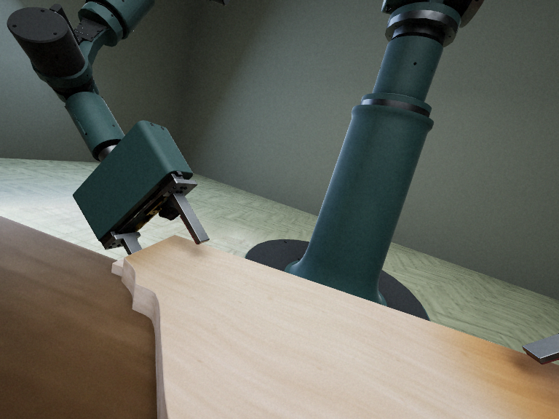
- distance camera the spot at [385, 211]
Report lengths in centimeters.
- 48.1 cm.
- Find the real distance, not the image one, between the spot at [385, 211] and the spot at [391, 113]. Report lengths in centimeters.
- 17.9 cm.
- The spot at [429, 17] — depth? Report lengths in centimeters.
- 41.9 cm.
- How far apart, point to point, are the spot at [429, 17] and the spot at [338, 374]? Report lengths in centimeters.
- 54.3 cm.
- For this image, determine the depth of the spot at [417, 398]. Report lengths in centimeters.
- 18.3 cm.
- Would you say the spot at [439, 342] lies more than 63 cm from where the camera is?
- Nope.
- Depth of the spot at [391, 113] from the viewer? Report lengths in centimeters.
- 44.3 cm.
